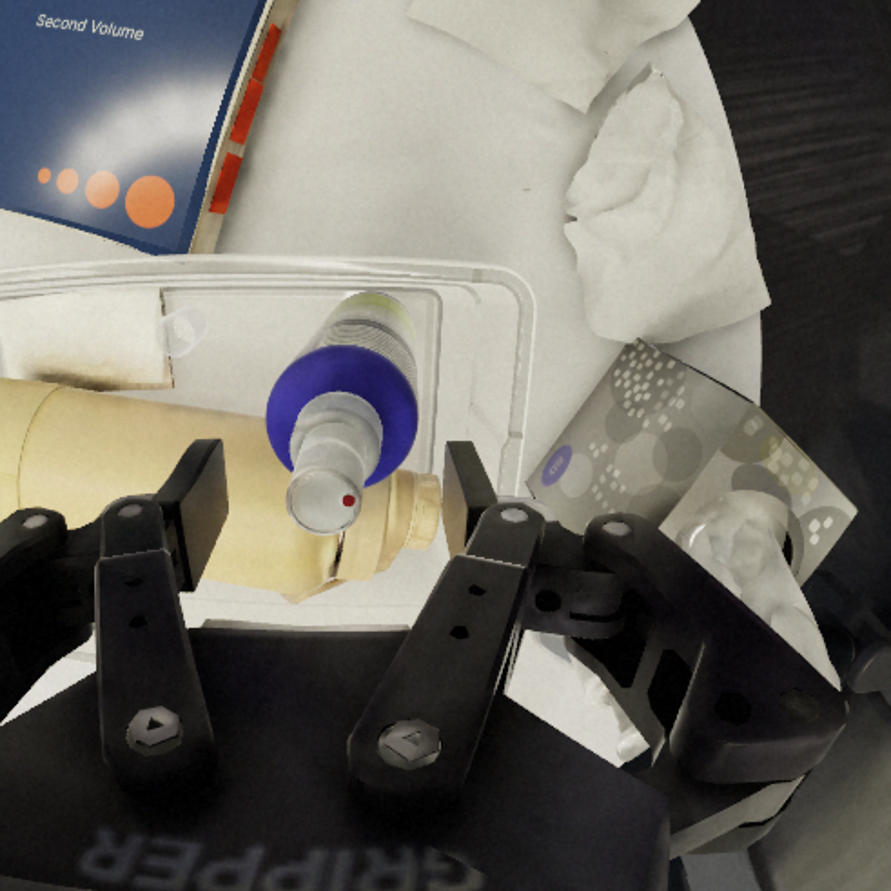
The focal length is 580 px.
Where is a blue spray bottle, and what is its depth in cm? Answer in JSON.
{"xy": [381, 338], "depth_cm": 21.1}
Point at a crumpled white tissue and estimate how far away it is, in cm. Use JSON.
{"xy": [645, 249], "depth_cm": 26.9}
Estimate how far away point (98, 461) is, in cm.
25.7
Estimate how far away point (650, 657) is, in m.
0.079
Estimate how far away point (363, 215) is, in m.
0.302
